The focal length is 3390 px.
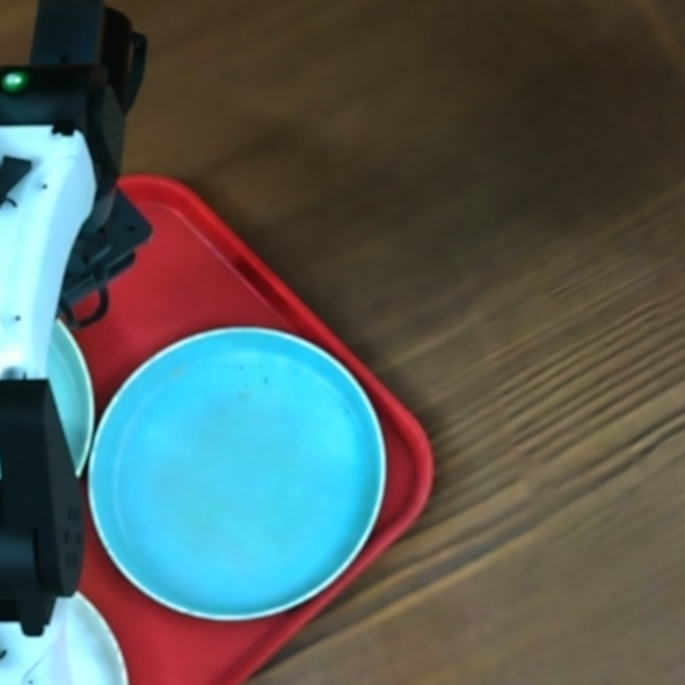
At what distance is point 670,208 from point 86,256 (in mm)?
385

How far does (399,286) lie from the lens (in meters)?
2.119

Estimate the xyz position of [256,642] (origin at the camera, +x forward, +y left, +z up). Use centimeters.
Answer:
(206.5, 5.2, -18.3)

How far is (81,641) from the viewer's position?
2.079m

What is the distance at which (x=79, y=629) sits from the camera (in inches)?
81.93

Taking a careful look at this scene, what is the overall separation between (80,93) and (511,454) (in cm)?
40.4

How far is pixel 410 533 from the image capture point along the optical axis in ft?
6.802

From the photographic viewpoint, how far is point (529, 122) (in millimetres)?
2137

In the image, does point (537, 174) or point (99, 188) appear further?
point (537, 174)

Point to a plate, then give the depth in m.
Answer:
(209,488), 2.094 m

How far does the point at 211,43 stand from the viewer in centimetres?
218.5

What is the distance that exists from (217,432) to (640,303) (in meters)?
0.274

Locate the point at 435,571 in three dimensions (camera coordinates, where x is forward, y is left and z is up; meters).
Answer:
(2.064, -0.057, -0.140)

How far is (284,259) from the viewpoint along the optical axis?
2136mm

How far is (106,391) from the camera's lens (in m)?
2.126

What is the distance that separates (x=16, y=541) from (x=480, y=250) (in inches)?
19.82
